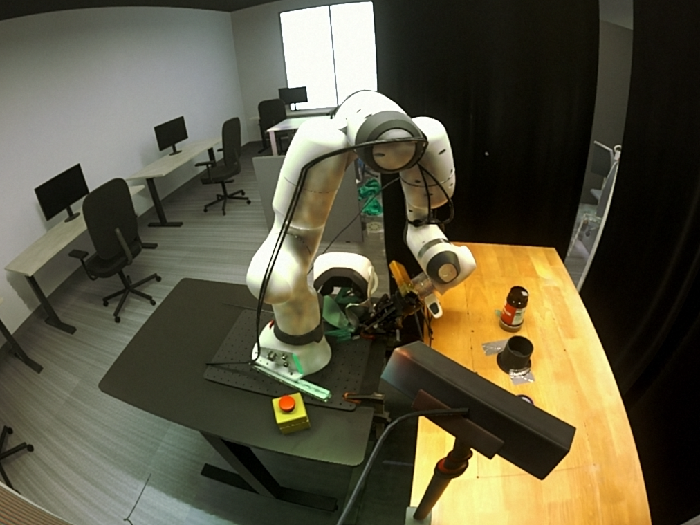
Question: Distance of point (463,359) from the lens?
Answer: About 0.865 meters

Question: Distance of point (97,470) from the lens?
Answer: About 1.253 meters

Question: Distance of the white vr headset at (326,266) from the lens?
Answer: About 0.936 meters

